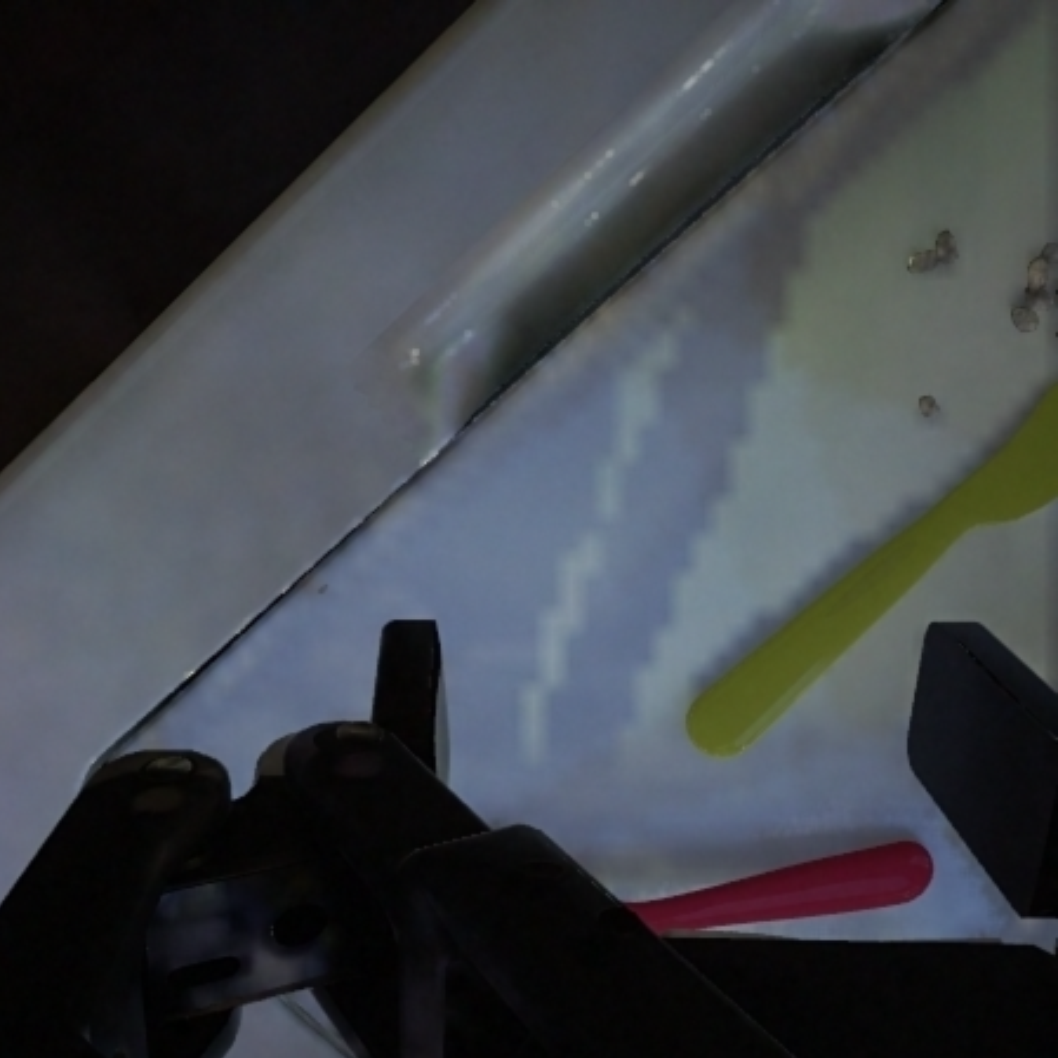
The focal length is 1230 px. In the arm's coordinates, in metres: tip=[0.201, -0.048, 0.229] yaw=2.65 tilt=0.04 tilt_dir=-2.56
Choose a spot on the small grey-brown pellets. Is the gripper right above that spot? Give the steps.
Small grey-brown pellets: pixel (1035, 283)
Spot straight below the gripper: (532, 409)
Offset right in the image ≈ 0.136 m
Offset up in the image ≈ 0.036 m
Image right, in the arm's axes = (cos(yaw), sin(yaw)) = (cos(2.65), sin(2.65)) = (-0.882, 0.472)
Image up, in the arm's axes = (-sin(yaw), cos(yaw)) = (-0.472, -0.882)
Move = offset right * image right + offset up * image up = 0.136 * (-0.882, 0.472) + 0.036 * (-0.472, -0.882) = (-0.137, 0.032) m
Target = tip + move = (0.201, -0.048) + (-0.137, 0.032) = (0.064, -0.016) m
Distance to move = sqrt((-0.137)^2 + 0.032^2) = 0.141 m
Lined up (within 0.02 m)? 0.141 >= 0.02, so no
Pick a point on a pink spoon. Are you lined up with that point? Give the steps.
Pink spoon: pixel (842, 875)
Spot straight below the gripper: (532, 409)
Offset right in the image ≈ 0.098 m
Offset up in the image ≈ -0.141 m
Image right, in the arm's axes = (cos(yaw), sin(yaw)) = (cos(2.65), sin(2.65)) = (-0.882, 0.472)
Image up, in the arm's axes = (-sin(yaw), cos(yaw)) = (-0.472, -0.882)
Move = offset right * image right + offset up * image up = 0.098 * (-0.882, 0.472) + (-0.141) * (-0.472, -0.882) = (-0.020, 0.171) m
Target = tip + move = (0.201, -0.048) + (-0.020, 0.171) = (0.181, 0.123) m
Distance to move = sqrt((-0.020)^2 + 0.171^2) = 0.172 m
Lined up (within 0.02 m)? 0.172 >= 0.02, so no
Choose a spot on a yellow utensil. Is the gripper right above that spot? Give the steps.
Yellow utensil: pixel (858, 594)
Spot straight below the gripper: (532, 409)
Offset right in the image ≈ 0.094 m
Offset up in the image ≈ -0.051 m
Image right, in the arm's axes = (cos(yaw), sin(yaw)) = (cos(2.65), sin(2.65)) = (-0.882, 0.472)
Image up, in the arm's axes = (-sin(yaw), cos(yaw)) = (-0.472, -0.882)
Move = offset right * image right + offset up * image up = 0.094 * (-0.882, 0.472) + (-0.051) * (-0.472, -0.882) = (-0.059, 0.089) m
Target = tip + move = (0.201, -0.048) + (-0.059, 0.089) = (0.142, 0.041) m
Distance to move = sqrt((-0.059)^2 + 0.089^2) = 0.107 m
Lined up (within 0.02 m)? 0.107 >= 0.02, so no
